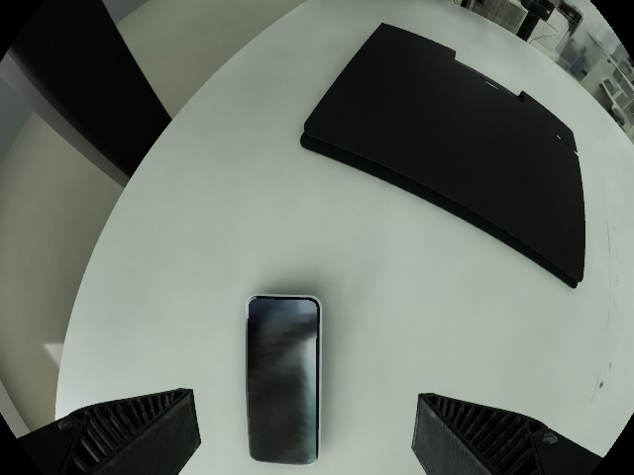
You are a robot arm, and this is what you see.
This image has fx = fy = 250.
(1) depth from camera for the black clipboard folder at pixel column 446, row 135
In mm, please. Leave out the unit.
Solution: 189
(2) How much more distant than the point at column 421, row 440 is the point at column 428, row 237? In mm, please. Leave out the unit.
Solution: 116
(3) How far is the point at column 402, row 73 from where the picture was taken? In mm, please. Leave out the unit.
Solution: 211
(4) Checking: how far is the point at column 434, row 168 from my camera right now? In mm, please. Leave out the unit.
Solution: 180
(5) What's the z-distance of the point at column 361, row 452 from the camera? In mm, please. Leave out the unit.
Solution: 130
(6) So how far is the black clipboard folder at pixel column 446, row 135 from the point at column 537, row 142? In mm, please. Leave out the unit.
Solution: 139
(7) depth from camera for the point at column 476, row 240
In mm, please. Leave out the unit.
Solution: 176
